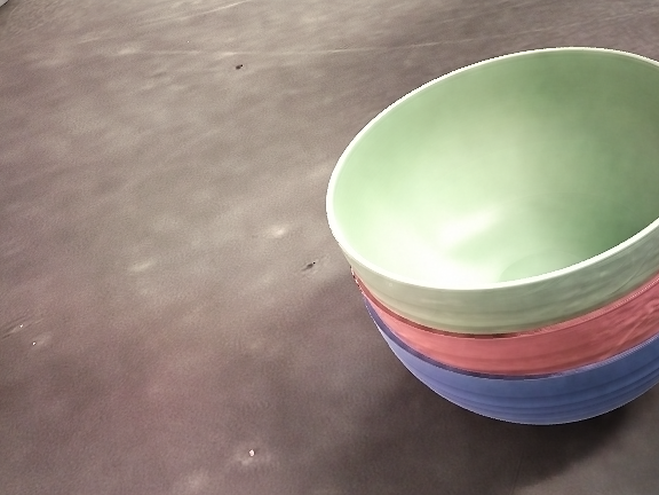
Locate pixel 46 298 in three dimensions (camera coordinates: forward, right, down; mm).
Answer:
(601, -165, 30)

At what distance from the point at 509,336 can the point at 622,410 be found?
0.354 feet

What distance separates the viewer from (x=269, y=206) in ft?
1.971

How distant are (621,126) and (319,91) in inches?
10.76

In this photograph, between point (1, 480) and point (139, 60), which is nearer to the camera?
point (1, 480)

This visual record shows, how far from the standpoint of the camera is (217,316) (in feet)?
1.797

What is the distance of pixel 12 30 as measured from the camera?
2.860ft

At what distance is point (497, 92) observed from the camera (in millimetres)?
454

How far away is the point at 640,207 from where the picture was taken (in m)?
0.429

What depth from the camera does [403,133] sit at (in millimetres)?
451

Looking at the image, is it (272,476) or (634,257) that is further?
(272,476)

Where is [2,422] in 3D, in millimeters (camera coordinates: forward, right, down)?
(539, -171, 91)

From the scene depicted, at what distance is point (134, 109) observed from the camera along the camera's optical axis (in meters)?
0.722

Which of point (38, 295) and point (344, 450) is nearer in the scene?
point (344, 450)

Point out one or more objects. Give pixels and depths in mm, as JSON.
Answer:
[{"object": "blue bowl", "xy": [656, 361], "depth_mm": 376}, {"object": "green bowl", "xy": [466, 166], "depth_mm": 464}, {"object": "red bowl", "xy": [592, 343], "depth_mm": 356}]

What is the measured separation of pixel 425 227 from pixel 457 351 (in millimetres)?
96

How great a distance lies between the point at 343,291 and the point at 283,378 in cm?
5.9

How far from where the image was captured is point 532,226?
1.499 feet
